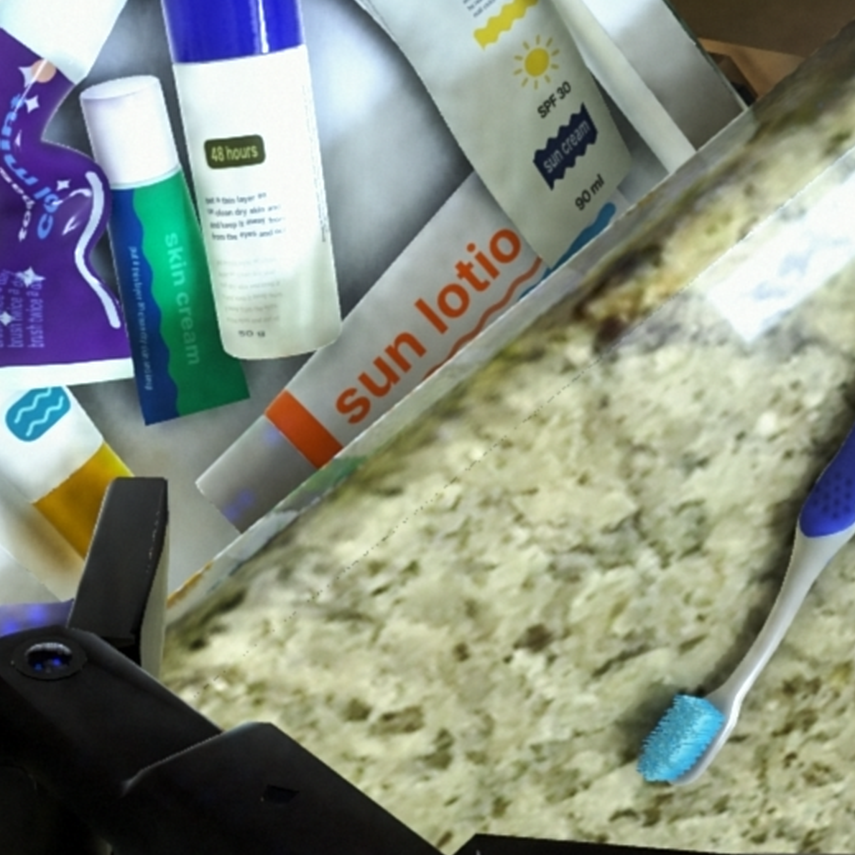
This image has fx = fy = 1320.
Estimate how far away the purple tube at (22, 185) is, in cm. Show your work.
True size ≈ 10.1 cm
Edges: (6, 29), (43, 387)
Size in pixels = √((43 - 6)² + (387 - 29)²) = 360 px
Depth = focal length × true size / size in pixels = 1320 × 10.1 / 360 = 37.0 cm
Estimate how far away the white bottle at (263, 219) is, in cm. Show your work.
True size ≈ 8.3 cm
Edges: (239, 57), (284, 356)
Size in pixels = √((284 - 239)² + (356 - 57)²) = 302 px
Depth = focal length × true size / size in pixels = 1320 × 8.3 / 302 = 36.3 cm
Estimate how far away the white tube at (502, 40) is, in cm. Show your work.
True size ≈ 4.2 cm
Edges: (432, 95), (554, 1)
Size in pixels = √((554 - 432)² + (95 - 1)²) = 154 px
Depth = focal length × true size / size in pixels = 1320 × 4.2 / 154 = 36.0 cm
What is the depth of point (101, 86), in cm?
37.4
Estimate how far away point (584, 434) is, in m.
0.296
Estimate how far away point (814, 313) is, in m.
0.292
